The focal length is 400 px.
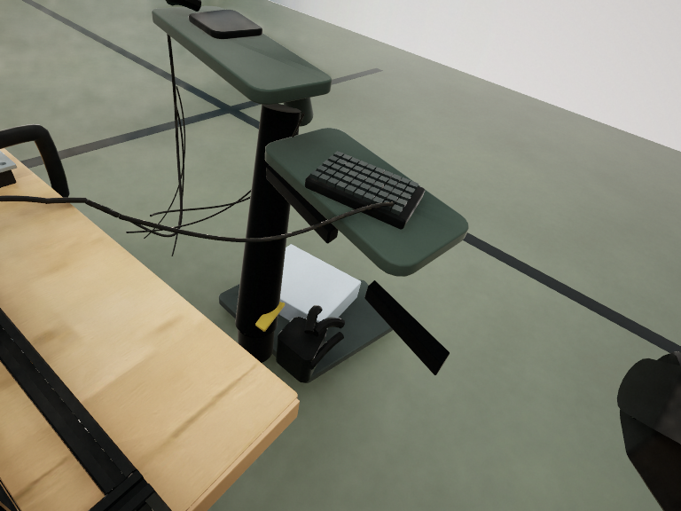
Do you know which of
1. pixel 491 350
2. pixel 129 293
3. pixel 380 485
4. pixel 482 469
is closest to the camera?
pixel 129 293

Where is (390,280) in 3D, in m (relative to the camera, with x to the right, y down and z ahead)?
(0.192, 0.097, 1.546)

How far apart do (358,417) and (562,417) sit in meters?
0.630

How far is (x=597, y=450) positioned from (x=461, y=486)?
45.0 centimetres

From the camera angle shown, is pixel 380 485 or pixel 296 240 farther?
pixel 296 240

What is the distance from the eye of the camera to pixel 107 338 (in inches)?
13.37

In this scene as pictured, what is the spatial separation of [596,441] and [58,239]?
1401 millimetres

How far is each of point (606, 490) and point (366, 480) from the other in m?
0.653

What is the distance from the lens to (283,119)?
2.615 ft

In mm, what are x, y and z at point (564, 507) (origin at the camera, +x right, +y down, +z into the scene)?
(569, 639, 1023)

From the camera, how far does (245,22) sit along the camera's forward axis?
2.854ft

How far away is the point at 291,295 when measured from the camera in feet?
4.056

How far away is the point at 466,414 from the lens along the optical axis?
117.3cm

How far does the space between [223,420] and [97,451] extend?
0.267 ft

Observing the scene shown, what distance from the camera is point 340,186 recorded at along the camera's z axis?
640 millimetres

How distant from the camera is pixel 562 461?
1.112 metres

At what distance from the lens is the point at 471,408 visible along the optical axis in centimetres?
119.1

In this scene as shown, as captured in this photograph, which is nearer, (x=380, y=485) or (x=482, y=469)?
(x=380, y=485)

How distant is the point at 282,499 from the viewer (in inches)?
36.87

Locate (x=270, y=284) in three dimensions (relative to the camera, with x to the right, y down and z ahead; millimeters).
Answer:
(-169, 70, 980)

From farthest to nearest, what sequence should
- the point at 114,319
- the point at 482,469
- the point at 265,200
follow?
the point at 482,469, the point at 265,200, the point at 114,319

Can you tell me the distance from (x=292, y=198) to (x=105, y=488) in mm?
533

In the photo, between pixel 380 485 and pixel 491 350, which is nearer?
pixel 380 485
